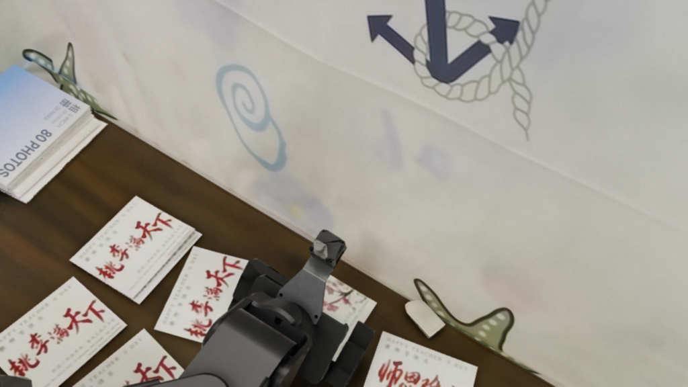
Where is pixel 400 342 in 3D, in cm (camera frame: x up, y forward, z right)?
(-16.6, 66.4, 6.3)

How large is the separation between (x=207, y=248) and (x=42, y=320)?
0.190 m

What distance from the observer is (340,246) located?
1.790ft

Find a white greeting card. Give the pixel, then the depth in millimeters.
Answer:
(110,254), 688 millimeters

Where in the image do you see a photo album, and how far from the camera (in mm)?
(80,135), 788 mm

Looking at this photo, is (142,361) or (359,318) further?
(359,318)

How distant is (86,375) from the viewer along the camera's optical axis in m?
0.606

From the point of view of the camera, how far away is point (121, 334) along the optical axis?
2.093ft

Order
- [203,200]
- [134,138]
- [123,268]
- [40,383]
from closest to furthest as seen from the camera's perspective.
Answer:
1. [40,383]
2. [123,268]
3. [203,200]
4. [134,138]

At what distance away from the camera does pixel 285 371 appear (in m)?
0.473

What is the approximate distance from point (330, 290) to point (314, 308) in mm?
134

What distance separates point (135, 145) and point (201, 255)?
0.655ft

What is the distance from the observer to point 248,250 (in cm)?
71.7

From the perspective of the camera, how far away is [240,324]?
0.484 meters

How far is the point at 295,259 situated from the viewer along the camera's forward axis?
0.717 metres

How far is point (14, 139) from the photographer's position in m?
0.745

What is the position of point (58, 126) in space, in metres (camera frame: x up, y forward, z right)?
(0.086, 0.769, -0.368)

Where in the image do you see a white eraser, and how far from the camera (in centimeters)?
(415,312), 67.9 centimeters

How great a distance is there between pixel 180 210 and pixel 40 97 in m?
0.248

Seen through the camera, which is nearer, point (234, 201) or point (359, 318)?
point (359, 318)
